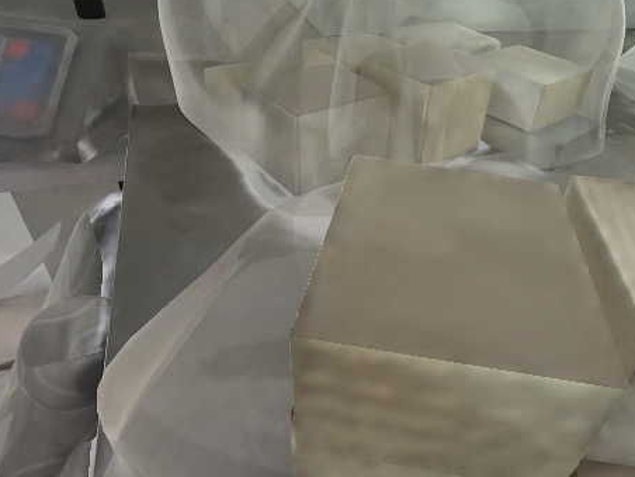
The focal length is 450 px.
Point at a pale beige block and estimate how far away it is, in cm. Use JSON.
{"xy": [440, 93], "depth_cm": 31.3}
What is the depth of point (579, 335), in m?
0.102
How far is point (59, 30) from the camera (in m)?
0.372
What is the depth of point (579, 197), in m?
0.149
